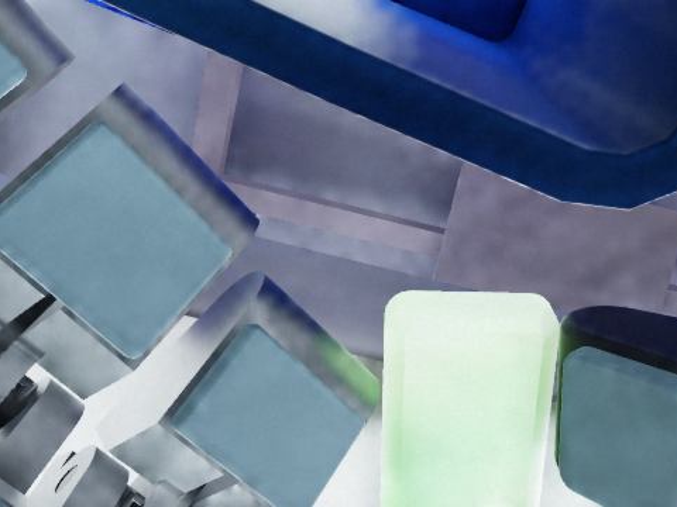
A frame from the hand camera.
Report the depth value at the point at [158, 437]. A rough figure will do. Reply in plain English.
Estimated at 9 cm.
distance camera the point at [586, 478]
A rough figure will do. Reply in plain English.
Approximately 10 cm.
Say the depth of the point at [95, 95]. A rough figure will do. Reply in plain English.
That's 86 cm.
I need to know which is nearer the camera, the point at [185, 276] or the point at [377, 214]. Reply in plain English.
It looks like the point at [185, 276] is nearer.
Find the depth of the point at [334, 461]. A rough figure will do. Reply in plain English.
The point at [334, 461] sits about 10 cm away.
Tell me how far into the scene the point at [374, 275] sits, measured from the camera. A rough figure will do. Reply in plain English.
About 15 cm from the camera.
